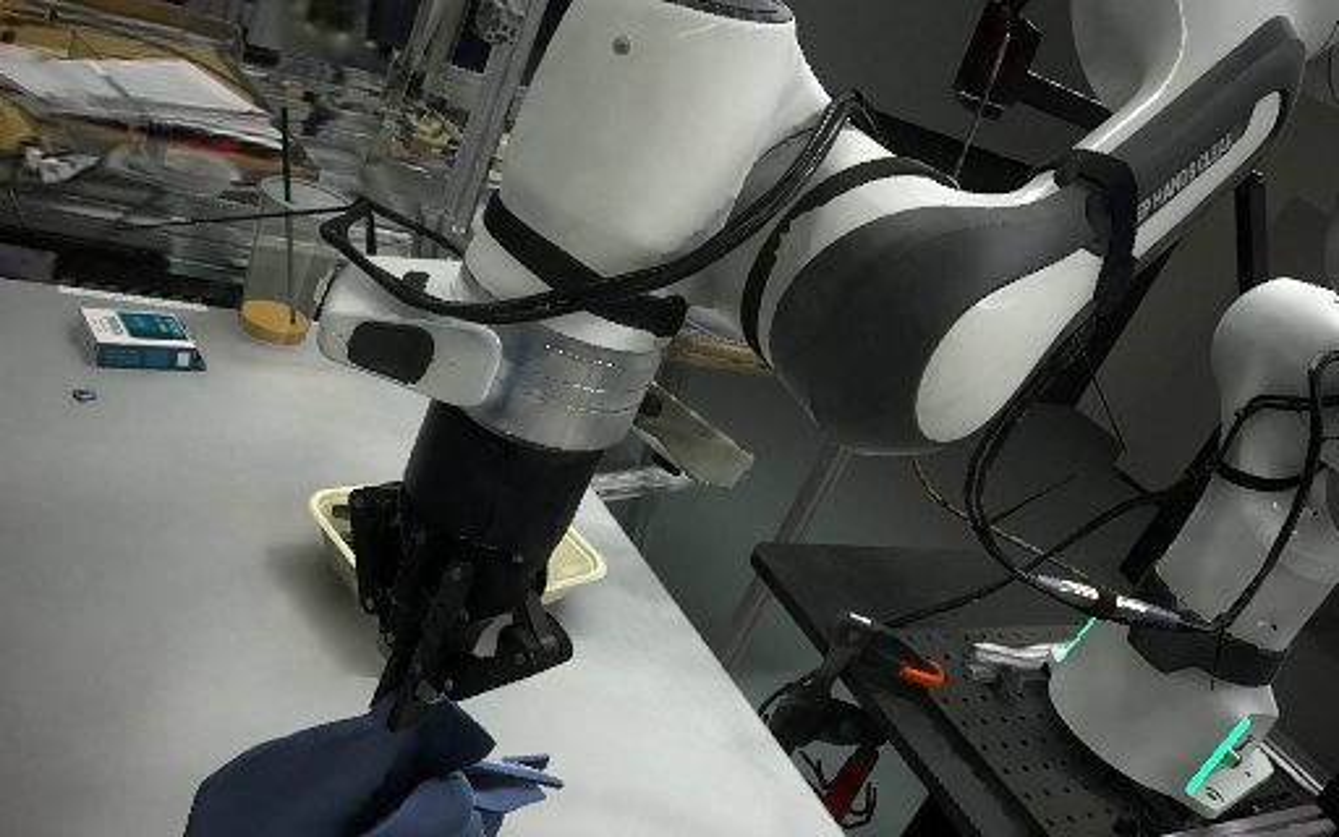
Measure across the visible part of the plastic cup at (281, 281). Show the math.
Real size ≈ 7.7 cm
Edge pixels: (246, 275), (326, 289)
Apparent size = √((326 − 246)² + (289 − 275)²) = 81 px
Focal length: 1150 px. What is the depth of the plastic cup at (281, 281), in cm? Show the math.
Distance = focal length × real size ÷ apparent size = 1150 × 7.7 ÷ 81 = 109.3 cm
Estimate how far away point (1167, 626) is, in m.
0.705
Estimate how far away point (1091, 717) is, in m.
0.931
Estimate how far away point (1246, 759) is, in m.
0.999
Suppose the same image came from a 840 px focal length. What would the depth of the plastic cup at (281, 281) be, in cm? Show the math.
Distance = focal length × real size ÷ apparent size = 840 × 7.7 ÷ 81 = 79.9 cm
